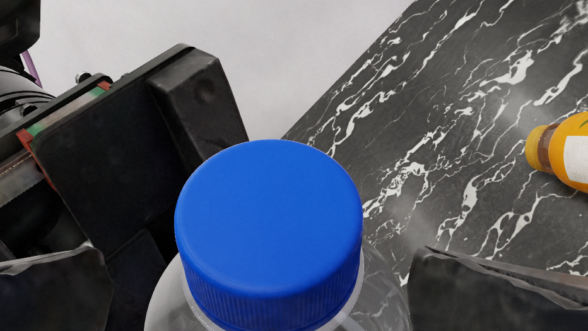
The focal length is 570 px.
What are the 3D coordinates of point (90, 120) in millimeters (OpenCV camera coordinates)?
(-60, -13, 168)

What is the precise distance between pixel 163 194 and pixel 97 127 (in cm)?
3.8

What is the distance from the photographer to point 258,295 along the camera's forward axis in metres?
0.081

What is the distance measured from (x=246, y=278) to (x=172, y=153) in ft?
0.392

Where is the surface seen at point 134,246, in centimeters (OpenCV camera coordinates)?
(-5.5, 2.8, 19.9)

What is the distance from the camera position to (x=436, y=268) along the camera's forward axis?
0.100 metres

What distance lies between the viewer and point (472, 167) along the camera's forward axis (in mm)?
553

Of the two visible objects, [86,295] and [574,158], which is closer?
[86,295]

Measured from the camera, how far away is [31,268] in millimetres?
85

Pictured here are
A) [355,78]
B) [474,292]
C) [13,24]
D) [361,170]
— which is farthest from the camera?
[355,78]

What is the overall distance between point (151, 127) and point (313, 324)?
0.365 feet

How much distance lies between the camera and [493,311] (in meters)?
0.076

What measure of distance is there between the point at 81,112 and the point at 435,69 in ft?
1.819

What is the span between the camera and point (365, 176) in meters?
0.656

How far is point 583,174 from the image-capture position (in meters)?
0.411

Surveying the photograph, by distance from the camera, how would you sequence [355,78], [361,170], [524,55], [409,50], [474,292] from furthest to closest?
[355,78] > [409,50] > [361,170] > [524,55] > [474,292]

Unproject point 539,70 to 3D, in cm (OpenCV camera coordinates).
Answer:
(23.8, -9.2, 55.3)

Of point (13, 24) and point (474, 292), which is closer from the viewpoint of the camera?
point (474, 292)

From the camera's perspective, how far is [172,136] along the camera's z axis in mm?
187

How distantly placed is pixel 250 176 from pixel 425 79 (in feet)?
1.978

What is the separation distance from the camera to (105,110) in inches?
6.70

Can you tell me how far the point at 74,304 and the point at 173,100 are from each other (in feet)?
0.267

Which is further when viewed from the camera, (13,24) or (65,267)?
(13,24)
